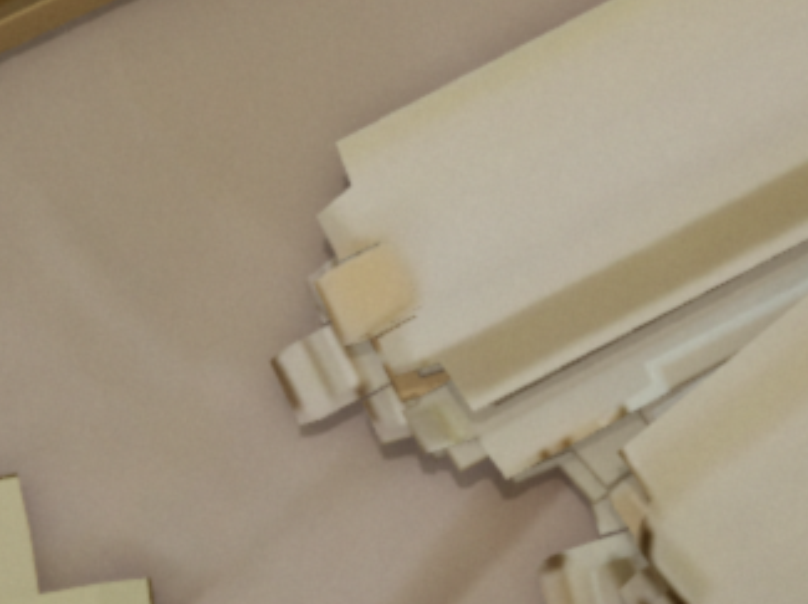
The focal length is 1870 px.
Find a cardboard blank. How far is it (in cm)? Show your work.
Location: (722, 172)
Opposite edges: (576, 17), (715, 287)
Size in the image = √((715 − 576)² + (287 − 17)²) = 304 px
Physical size ≈ 7.5 cm
Distance from the camera = focal length × physical size ÷ size in the image = 1870 × 7.5 ÷ 304 = 46.1 cm
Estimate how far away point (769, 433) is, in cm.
42.4
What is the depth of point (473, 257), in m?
0.449
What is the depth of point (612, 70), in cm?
45.6
